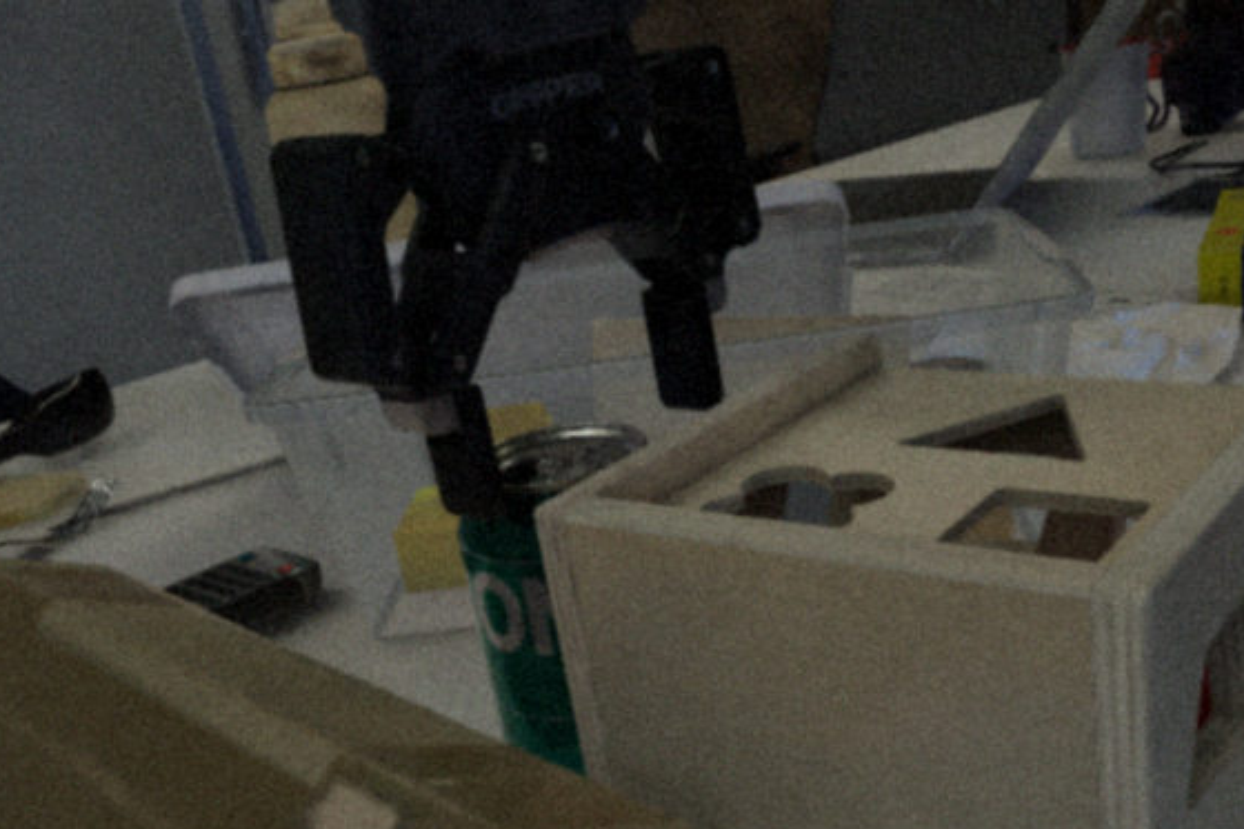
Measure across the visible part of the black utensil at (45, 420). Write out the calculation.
Real size ~ 4.2 cm
Opposite edges: (33, 393), (61, 453)
Size in pixels = sqrt((61 - 33)**2 + (453 - 393)**2) = 66 px
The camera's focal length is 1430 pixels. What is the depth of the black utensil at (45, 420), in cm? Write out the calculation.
Distance from the camera = focal length * real size / size in pixels = 1430 * 4.2 / 66 = 91.0 cm
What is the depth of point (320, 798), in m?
0.268
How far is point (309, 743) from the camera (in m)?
0.278
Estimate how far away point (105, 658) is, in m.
0.337
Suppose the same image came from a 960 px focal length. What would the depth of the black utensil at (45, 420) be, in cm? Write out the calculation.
Distance from the camera = focal length * real size / size in pixels = 960 * 4.2 / 66 = 61.1 cm
